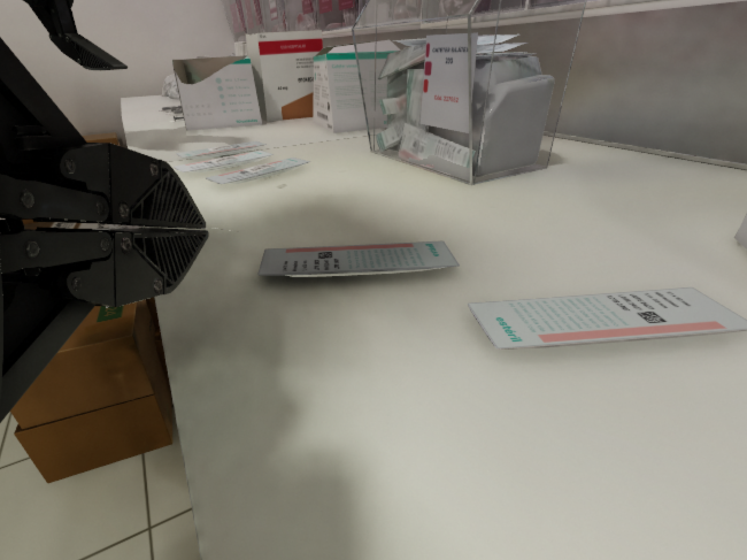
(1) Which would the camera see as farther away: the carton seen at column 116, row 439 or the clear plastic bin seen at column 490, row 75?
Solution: It would be the carton.
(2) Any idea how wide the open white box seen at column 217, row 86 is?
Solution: It's about 14.3 cm across.
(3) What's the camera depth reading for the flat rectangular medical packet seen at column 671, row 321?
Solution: Close to 18.5 cm.
